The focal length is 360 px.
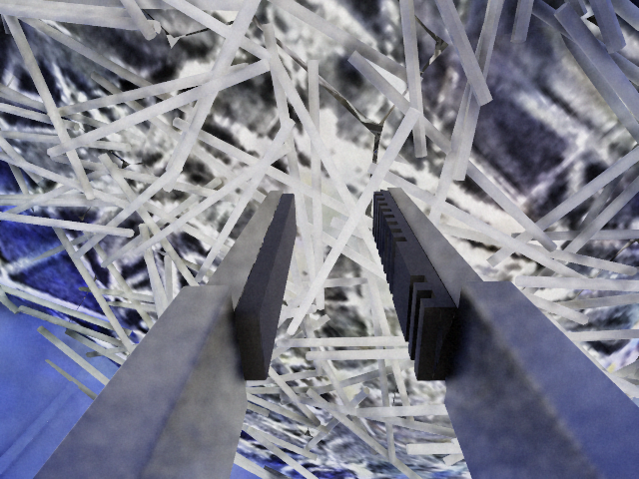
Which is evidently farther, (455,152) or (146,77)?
(146,77)

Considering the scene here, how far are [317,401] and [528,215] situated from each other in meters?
0.160

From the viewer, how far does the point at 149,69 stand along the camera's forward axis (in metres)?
0.164

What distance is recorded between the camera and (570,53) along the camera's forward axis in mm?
139

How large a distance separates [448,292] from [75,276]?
27.4 centimetres

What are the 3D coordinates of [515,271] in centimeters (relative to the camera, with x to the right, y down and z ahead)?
(9.4, 1.5, 16.9)

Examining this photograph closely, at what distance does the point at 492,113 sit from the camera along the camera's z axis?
0.478ft

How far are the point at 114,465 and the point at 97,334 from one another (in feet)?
0.889

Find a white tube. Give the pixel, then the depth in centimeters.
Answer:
[316, 191], 14.7 centimeters

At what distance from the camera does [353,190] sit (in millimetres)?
165

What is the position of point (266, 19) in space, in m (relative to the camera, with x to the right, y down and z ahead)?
(-0.021, -0.087, 0.141)

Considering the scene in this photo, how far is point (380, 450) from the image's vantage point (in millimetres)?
211

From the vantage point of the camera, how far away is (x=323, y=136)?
157 millimetres

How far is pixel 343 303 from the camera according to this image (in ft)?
0.664

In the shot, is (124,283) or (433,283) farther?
(124,283)

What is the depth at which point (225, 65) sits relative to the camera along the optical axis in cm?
13.0

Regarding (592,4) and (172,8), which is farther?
(172,8)

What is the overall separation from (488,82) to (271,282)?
0.134 metres
